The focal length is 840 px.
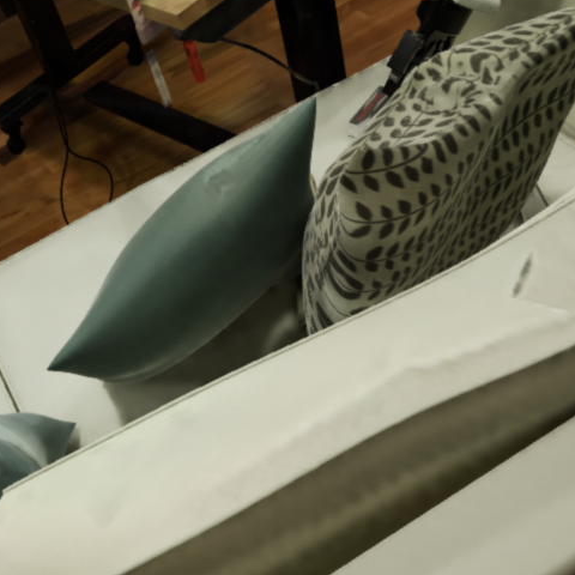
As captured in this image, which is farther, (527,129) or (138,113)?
(138,113)

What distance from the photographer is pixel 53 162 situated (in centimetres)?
241.3

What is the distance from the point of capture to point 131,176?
7.525 ft

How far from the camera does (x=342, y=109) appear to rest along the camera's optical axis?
1.462 m

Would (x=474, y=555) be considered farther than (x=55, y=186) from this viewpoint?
No

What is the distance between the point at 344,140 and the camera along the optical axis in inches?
55.47

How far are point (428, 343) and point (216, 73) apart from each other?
2.043 meters

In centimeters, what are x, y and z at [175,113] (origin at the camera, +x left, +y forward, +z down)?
(29.6, 224.2, -45.7)

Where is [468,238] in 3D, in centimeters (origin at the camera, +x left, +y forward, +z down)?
(-20.2, 97.0, -5.3)

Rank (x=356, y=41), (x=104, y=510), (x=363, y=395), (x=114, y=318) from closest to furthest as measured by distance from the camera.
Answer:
(x=104, y=510)
(x=363, y=395)
(x=114, y=318)
(x=356, y=41)

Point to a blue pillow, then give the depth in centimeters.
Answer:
(200, 236), 90.1 centimeters

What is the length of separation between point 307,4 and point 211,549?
1.185m

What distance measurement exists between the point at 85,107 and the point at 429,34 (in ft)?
5.069

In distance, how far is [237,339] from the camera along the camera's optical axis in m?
1.172

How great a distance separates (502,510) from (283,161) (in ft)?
1.486

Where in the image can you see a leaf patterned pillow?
(380, 204)

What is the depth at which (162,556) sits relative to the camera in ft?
1.847

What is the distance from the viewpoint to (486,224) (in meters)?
0.981

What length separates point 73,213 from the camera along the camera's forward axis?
7.324ft
